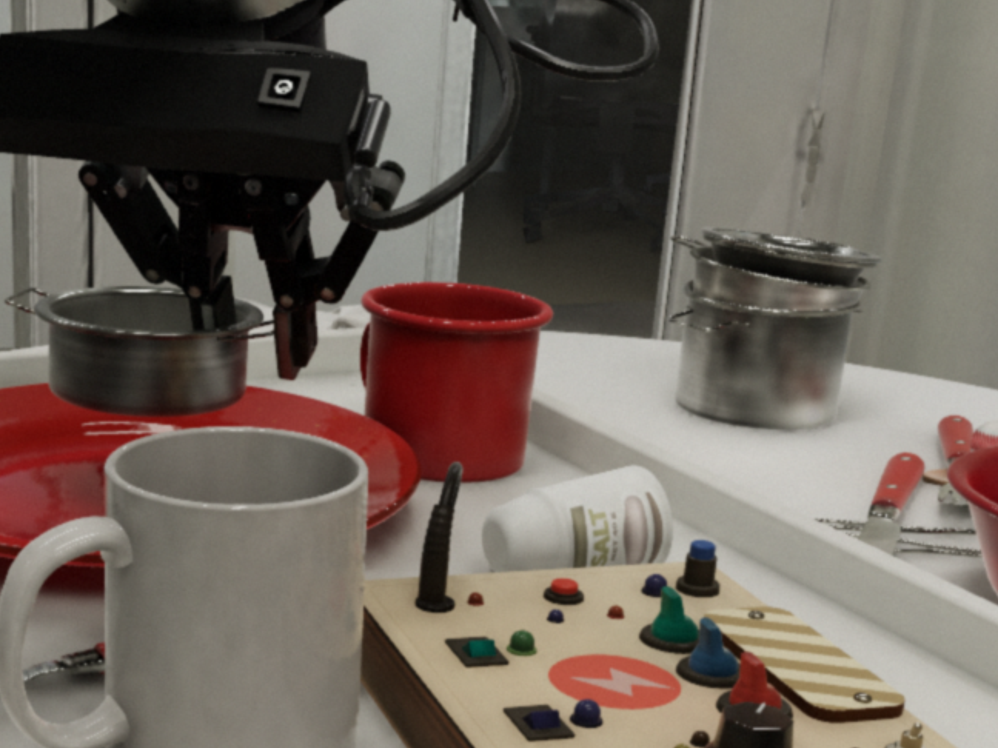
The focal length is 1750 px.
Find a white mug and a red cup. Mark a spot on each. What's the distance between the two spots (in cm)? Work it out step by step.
White mug: pixel (259, 591), depth ~ 50.9 cm
Red cup: pixel (476, 348), depth ~ 81.0 cm
Difference across the image ~ 14.8 cm
Depth difference = 81.0 - 50.9 = 30.1 cm
Distance = sqrt(difference across the image**2 + depth difference**2) = sqrt(14.8**2 + 30.1**2) = 33.5 cm
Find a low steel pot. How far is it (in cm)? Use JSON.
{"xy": [168, 360], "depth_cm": 72.9}
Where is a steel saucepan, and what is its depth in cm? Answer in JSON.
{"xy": [741, 288], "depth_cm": 94.5}
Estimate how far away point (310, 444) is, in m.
0.56
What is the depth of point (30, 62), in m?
0.59
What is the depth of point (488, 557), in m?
0.71
